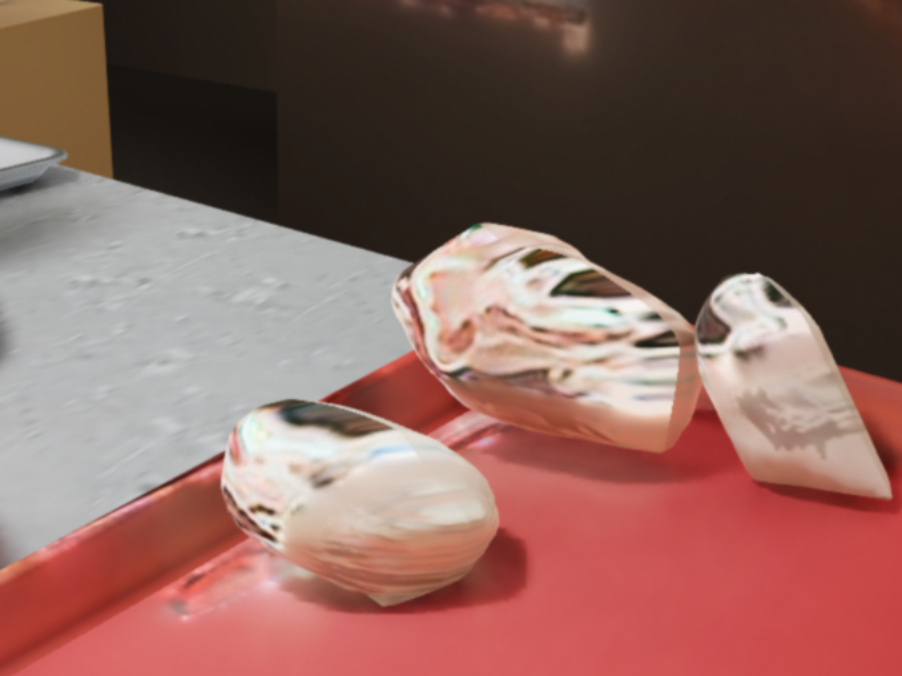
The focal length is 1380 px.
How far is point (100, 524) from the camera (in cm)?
54.9
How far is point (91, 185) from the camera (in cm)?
106.1
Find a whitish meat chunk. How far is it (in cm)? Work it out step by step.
Pixel: (751, 338)
Edges: (724, 278), (824, 489)
Apparent size = √((824 - 724)² + (489 - 278)²) = 233 px
Actual size ≈ 10.2 cm
Distance from the camera = focal length × actual size / apparent size = 1380 × 10.2 / 233 = 60.4 cm
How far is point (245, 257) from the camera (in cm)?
91.4
